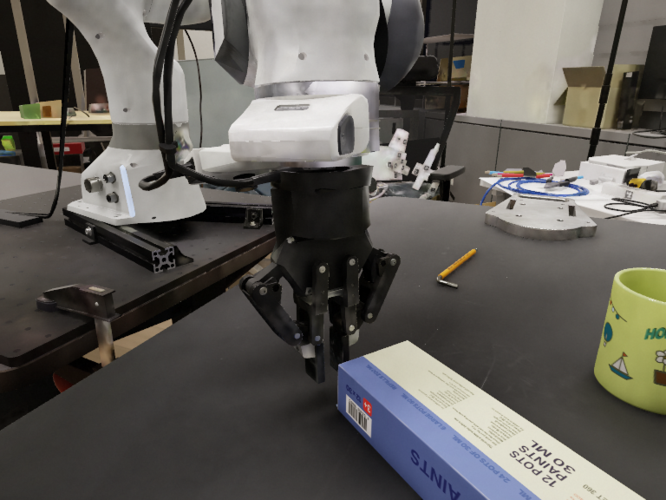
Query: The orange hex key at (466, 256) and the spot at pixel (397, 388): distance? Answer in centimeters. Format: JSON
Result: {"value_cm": 40.5}
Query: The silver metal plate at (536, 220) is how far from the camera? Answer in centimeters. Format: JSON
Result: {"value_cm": 84.2}
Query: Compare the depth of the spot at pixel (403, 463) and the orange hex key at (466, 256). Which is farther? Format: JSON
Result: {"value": "orange hex key at (466, 256)"}
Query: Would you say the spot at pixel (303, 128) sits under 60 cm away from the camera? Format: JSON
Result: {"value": true}
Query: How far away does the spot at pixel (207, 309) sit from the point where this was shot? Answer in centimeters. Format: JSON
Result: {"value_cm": 54.2}
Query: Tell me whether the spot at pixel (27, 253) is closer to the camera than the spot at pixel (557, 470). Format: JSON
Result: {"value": false}
